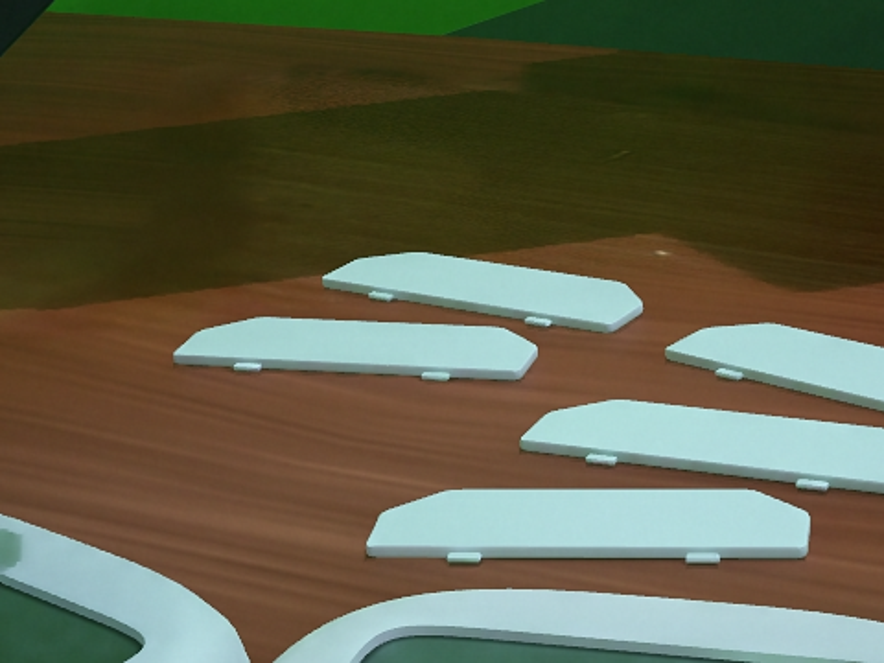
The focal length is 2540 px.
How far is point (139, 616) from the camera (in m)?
0.245
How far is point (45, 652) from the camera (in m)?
0.242
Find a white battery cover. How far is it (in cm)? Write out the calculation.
Location: (488, 516)
Edge pixels: (374, 526), (809, 526)
Size in the image = 809 - 374 = 435 px
Actual size: about 5.2 cm
Distance = focal length * actual size / size in the image = 2540 * 5.2 / 435 = 30.4 cm
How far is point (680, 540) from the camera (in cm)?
29.5
